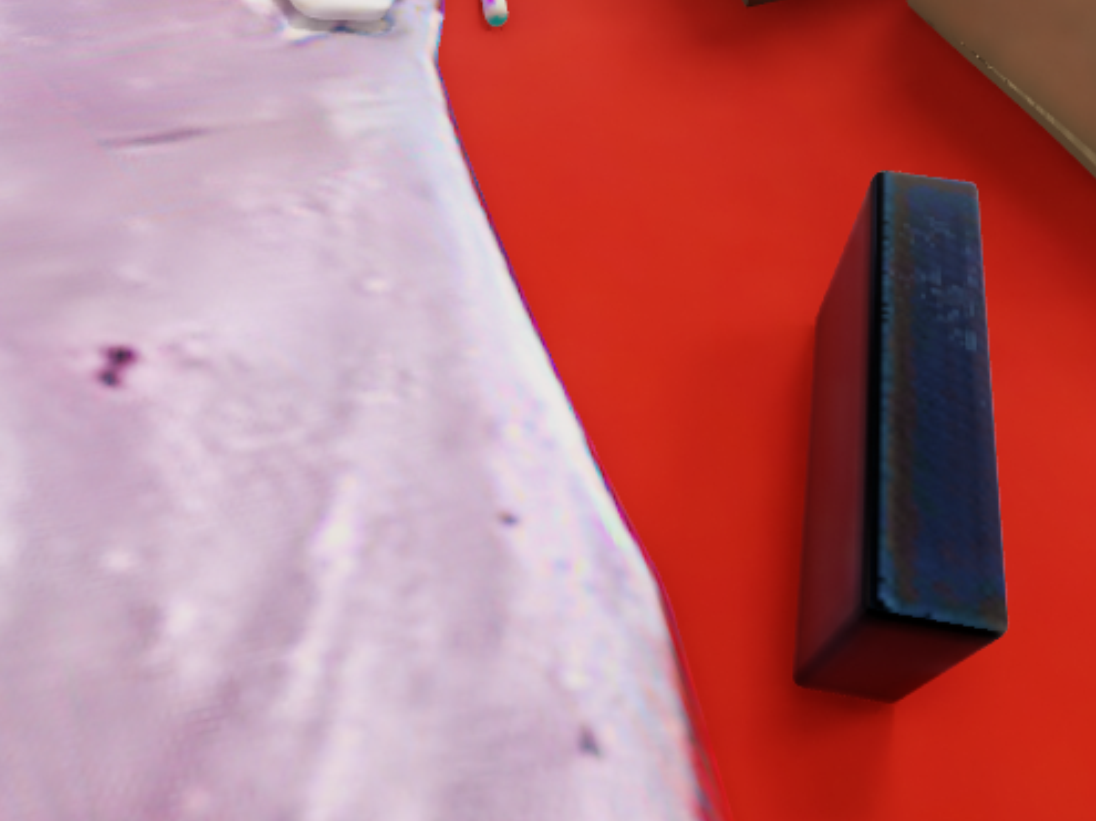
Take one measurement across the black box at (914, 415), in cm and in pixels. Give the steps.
Actual size: about 16.3 cm
Edge pixels: (895, 703), (930, 177)
Apparent size = sqrt((930 - 895)^2 + (703 - 177)^2) = 527 px
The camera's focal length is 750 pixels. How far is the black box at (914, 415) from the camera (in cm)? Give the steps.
Distance = focal length * actual size / apparent size = 750 * 16.3 / 527 = 23.2 cm
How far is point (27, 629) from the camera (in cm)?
23.8
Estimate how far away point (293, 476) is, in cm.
26.4
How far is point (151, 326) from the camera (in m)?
0.293
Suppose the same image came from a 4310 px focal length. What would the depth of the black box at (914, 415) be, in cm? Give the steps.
Distance = focal length * actual size / apparent size = 4310 * 16.3 / 527 = 133.3 cm
